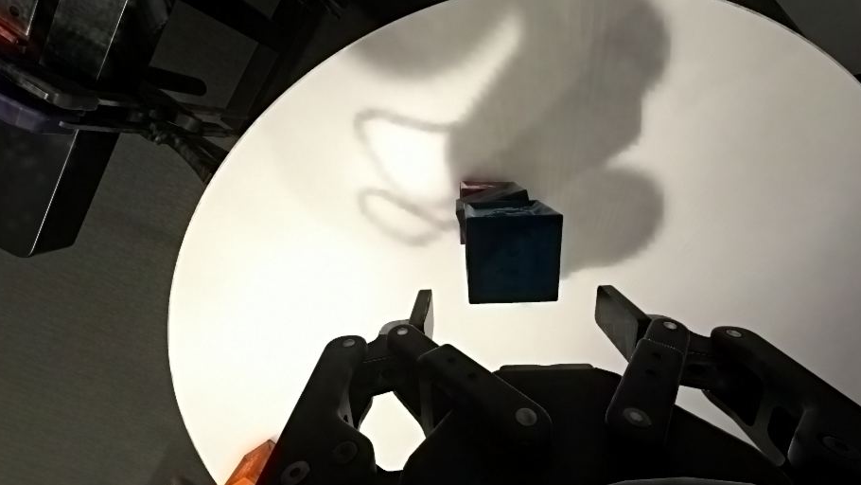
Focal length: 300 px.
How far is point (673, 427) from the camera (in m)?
0.073
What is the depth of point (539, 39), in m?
0.281
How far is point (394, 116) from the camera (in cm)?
30.1
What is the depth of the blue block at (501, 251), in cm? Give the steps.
Real size ≈ 5.5 cm
Edges: (465, 253), (560, 250)
Apparent size = √((560 − 465)² + (253 − 250)²) = 95 px
Distance = focal length × real size ÷ apparent size = 300 × 5.5 ÷ 95 = 17.4 cm
